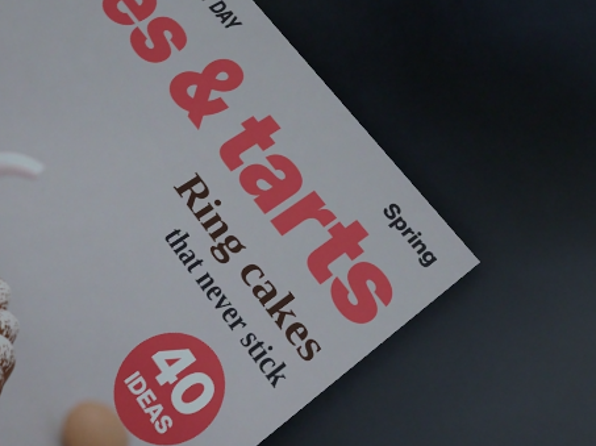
Is the distance from the camera to point (282, 444) greater than the distance to point (137, 55)? Write 1 for yes and 0 for no.
Answer: 0
Is the distance from the camera to point (8, 358) greater than the distance to point (103, 112)? Write 1 for yes and 0 for no.
Answer: 0
Is the distance from the camera to point (224, 3) greater than the distance to point (7, 417)? Write 1 for yes and 0 for no.
Answer: 1
Quick check: how far is point (282, 444) from point (137, 55) (inches)?
Answer: 5.2
